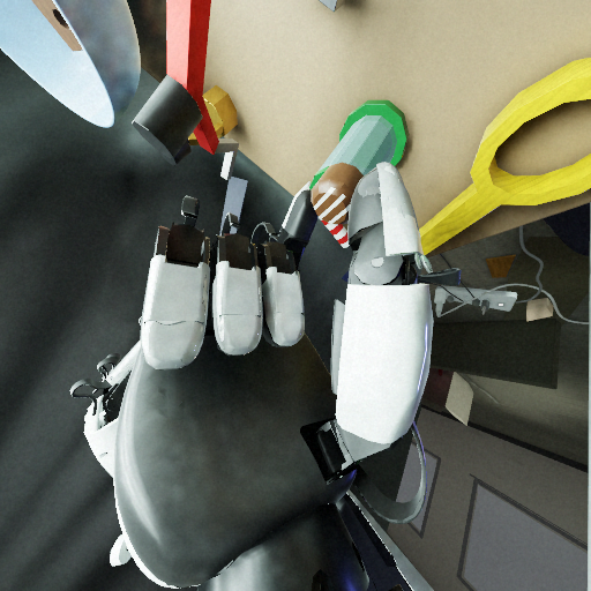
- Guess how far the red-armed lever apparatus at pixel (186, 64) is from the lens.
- 7.9 centimetres
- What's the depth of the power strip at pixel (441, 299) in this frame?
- 120.7 centimetres
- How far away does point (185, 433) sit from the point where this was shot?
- 6.1 centimetres
